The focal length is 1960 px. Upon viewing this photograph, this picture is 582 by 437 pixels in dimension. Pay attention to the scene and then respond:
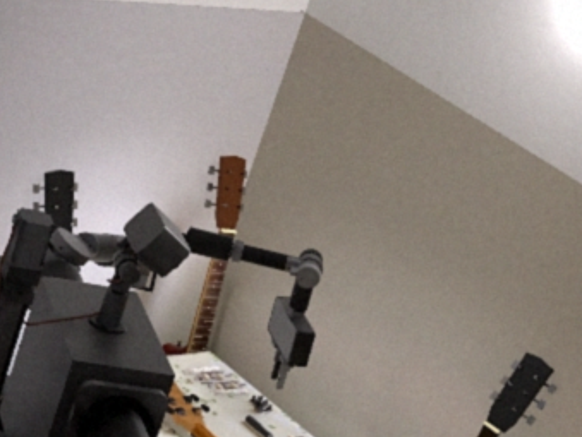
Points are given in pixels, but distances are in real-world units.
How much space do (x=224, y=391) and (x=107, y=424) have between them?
3.646ft

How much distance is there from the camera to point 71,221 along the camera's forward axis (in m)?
4.347

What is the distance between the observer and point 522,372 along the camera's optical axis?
4.162 m

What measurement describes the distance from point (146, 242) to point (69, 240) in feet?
1.548

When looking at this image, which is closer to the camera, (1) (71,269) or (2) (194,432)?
(1) (71,269)

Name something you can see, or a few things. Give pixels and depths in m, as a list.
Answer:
- acoustic guitar (229,211): 4.649 m
- black guitar (531,384): 4.138 m

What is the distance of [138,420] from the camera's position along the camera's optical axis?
10.456 ft

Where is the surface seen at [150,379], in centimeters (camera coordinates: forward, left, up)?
(324.8, 23.3, -26.7)

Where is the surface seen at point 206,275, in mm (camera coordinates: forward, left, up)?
(4657, 200, -135)

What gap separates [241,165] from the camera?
4667 millimetres

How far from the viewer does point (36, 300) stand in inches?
135.42

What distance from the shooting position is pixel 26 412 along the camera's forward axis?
3.378 m

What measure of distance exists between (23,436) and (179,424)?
0.696m

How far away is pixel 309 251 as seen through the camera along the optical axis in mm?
4104

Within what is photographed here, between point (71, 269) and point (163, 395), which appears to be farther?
point (71, 269)

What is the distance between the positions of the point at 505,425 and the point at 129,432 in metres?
1.229

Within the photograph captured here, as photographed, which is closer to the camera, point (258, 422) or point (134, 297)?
point (134, 297)

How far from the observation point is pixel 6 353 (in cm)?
323.9
